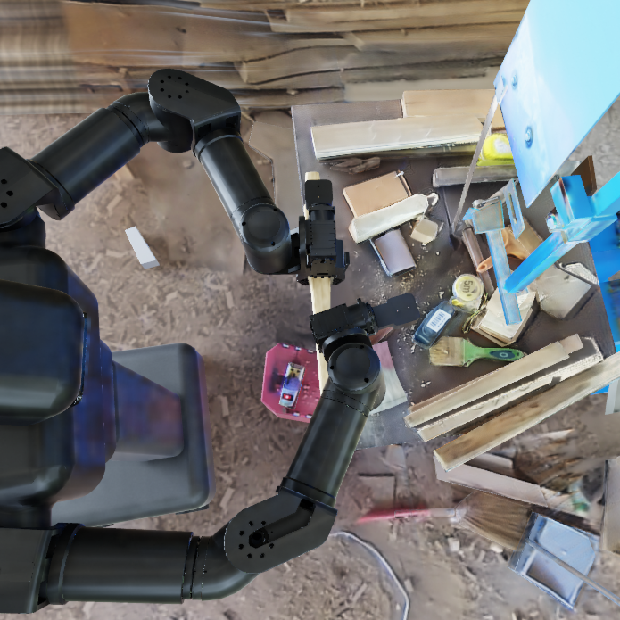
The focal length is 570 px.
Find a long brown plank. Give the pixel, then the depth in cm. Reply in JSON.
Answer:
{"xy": [488, 432], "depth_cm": 112.3}

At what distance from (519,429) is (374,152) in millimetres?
683

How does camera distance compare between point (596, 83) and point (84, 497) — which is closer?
point (596, 83)

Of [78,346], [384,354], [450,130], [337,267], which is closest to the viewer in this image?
[78,346]

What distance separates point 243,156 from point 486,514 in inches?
56.37

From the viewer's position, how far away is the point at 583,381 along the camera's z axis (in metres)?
1.145

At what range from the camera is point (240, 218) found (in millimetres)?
900

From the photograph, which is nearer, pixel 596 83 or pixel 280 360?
pixel 596 83

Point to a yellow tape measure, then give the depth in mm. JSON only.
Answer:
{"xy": [472, 289], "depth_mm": 1200}

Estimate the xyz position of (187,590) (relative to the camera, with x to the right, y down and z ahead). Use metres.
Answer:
(-0.146, 0.341, 0.716)

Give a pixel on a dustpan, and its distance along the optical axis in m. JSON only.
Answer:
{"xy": [557, 573], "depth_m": 1.778}

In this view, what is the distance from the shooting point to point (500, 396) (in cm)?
116.4

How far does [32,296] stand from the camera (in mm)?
656

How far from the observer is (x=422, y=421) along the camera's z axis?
109.1cm

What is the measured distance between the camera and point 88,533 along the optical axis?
2.413 feet

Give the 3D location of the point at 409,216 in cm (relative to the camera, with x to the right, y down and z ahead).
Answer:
(21.9, -20.5, 123.9)

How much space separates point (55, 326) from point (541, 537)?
1705mm

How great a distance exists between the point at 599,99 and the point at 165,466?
1431mm

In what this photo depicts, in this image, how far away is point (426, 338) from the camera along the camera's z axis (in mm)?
1173

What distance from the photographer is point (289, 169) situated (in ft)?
6.904
